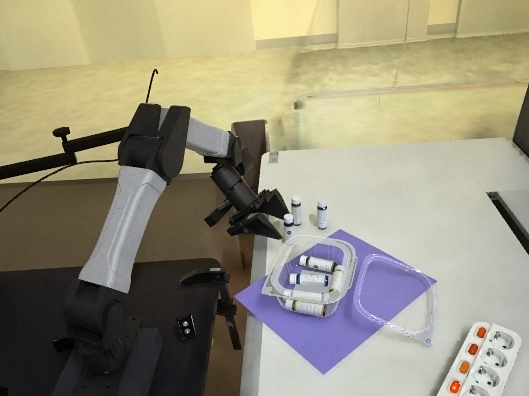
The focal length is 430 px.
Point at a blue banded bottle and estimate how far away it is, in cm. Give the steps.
Pixel: (304, 280)
Edges: (290, 278), (327, 281)
Apparent span = sqrt((327 - 290)^2 + (281 - 278)^2) = 37 px
Actual span ≈ 7.7 cm
Distance from the camera = focal length * actual span / apparent span = 430 * 7.7 / 37 = 89.5 cm
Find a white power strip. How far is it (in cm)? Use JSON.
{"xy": [469, 384], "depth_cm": 65.7}
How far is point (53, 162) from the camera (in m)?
0.888
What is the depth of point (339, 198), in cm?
116.8
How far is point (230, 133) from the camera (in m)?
0.912
